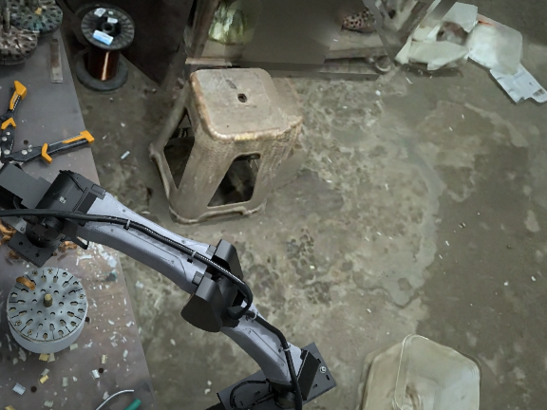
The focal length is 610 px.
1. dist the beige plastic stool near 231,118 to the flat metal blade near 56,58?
~0.56 m
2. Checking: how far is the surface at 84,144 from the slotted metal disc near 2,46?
~0.26 m
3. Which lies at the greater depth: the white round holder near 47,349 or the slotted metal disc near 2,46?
The slotted metal disc
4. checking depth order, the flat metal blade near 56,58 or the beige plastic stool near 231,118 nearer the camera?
The flat metal blade
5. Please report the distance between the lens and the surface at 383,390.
~1.79 m
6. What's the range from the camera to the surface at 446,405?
~1.95 m
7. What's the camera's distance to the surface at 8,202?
~0.84 m
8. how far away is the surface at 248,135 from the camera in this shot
~1.73 m
